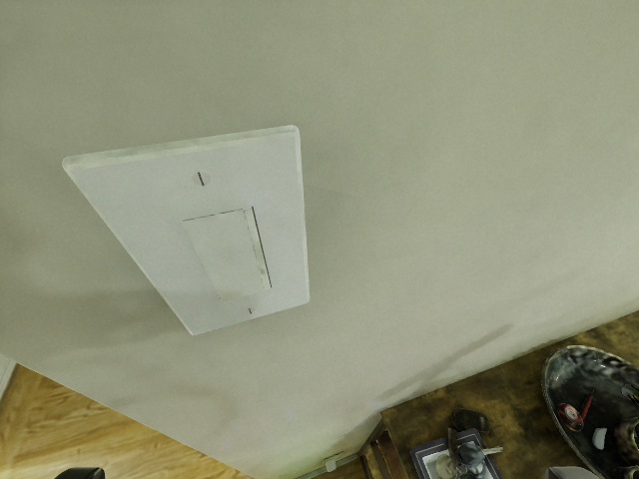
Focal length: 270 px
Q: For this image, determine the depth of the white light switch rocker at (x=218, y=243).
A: About 12.6 cm.
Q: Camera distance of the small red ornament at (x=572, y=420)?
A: About 52.6 cm.
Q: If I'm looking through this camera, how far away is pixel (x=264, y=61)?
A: About 8.7 cm.
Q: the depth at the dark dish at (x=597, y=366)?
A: About 61.7 cm.
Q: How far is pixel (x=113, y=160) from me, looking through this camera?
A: About 9.0 cm.
